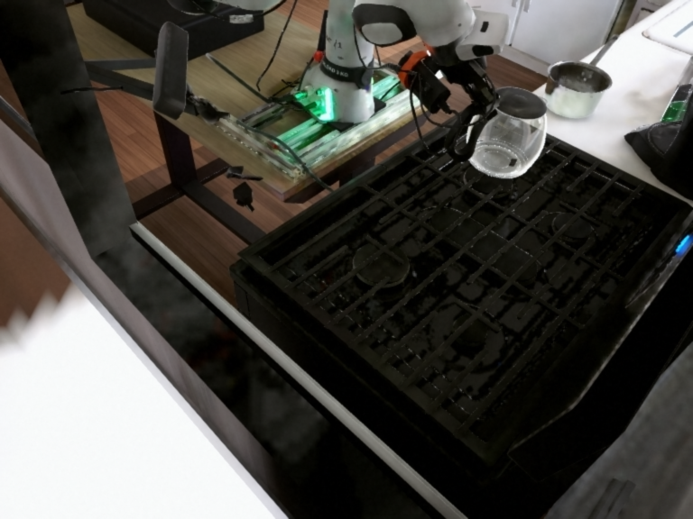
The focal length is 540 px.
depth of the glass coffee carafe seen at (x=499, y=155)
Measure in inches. roughly 41.3 in
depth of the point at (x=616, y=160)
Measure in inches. roughly 49.0 in
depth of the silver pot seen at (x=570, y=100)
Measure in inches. roughly 51.6 in
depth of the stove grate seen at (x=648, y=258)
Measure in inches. roughly 39.2 in
